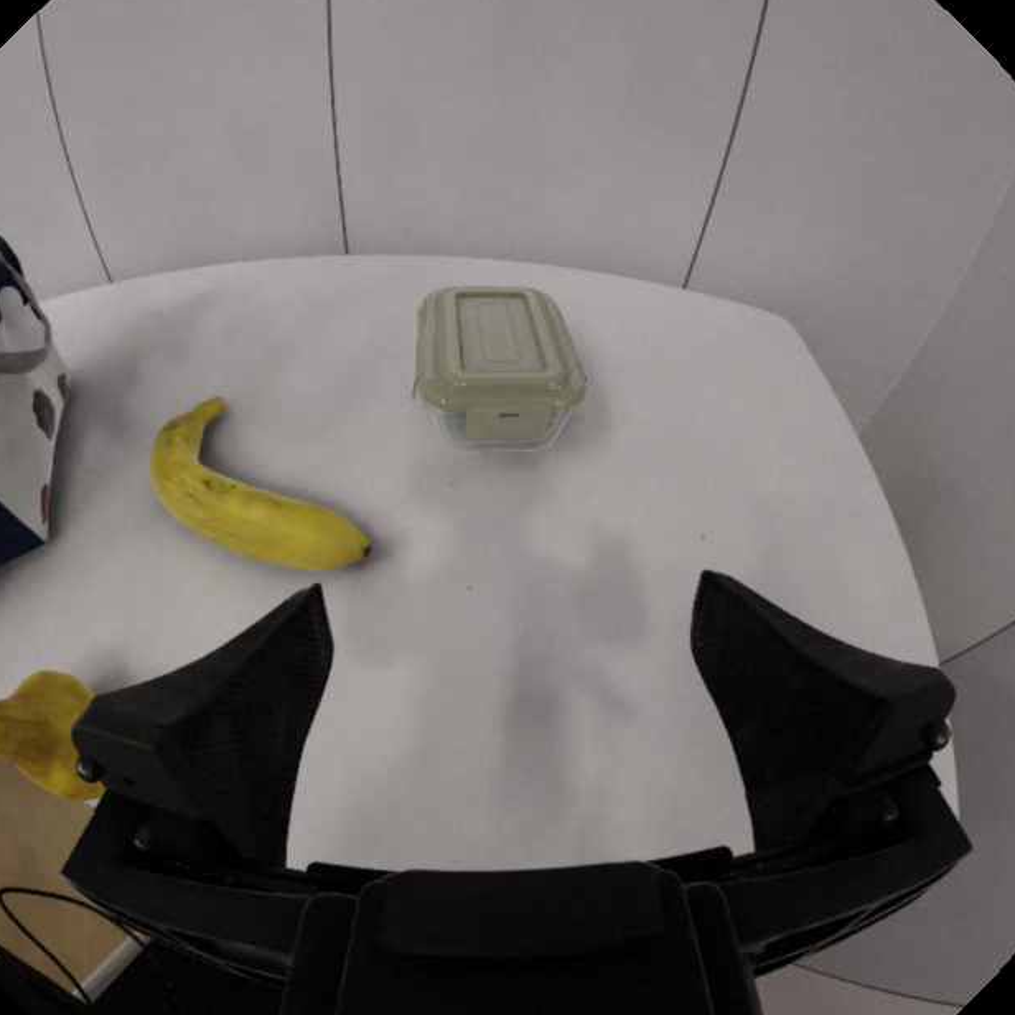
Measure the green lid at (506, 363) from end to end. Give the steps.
Physical span ≈ 10.5 cm
Edge pixels: (413, 363), (581, 363)
Span in the image = 581 − 413 = 168 px
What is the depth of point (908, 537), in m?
0.462
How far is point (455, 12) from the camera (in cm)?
24.8
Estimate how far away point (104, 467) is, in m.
0.285
